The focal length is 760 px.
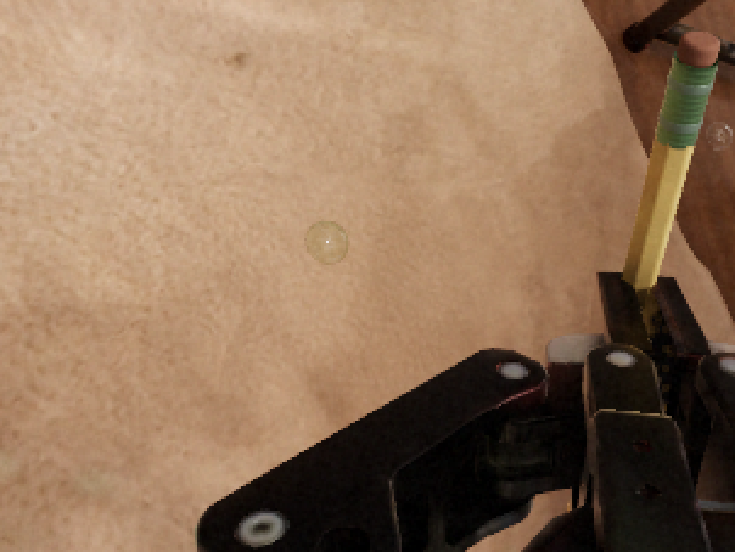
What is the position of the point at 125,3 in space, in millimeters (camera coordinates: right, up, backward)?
(-101, 117, -347)

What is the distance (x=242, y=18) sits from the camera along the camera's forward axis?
14.32 inches

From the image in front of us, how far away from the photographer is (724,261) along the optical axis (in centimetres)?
44.0

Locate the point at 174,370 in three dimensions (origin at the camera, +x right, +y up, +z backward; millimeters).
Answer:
(-75, -38, -318)

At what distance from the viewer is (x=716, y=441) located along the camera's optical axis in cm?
10.8

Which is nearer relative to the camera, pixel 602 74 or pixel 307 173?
pixel 307 173

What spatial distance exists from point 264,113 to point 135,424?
5.72 inches

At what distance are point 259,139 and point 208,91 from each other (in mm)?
30

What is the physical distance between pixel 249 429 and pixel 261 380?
0.81 inches

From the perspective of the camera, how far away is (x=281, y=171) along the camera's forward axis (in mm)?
352

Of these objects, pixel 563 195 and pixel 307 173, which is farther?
pixel 563 195

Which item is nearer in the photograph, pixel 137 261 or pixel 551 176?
pixel 137 261

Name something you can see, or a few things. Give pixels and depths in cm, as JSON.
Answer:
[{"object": "yellow pencil", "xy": [682, 120], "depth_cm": 12.4}]

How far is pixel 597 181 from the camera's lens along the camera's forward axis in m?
0.411

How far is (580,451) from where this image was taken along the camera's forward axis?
12.3 cm

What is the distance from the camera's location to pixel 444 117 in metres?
0.390

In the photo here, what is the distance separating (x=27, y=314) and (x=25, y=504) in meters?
0.069

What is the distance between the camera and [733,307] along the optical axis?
43.5cm
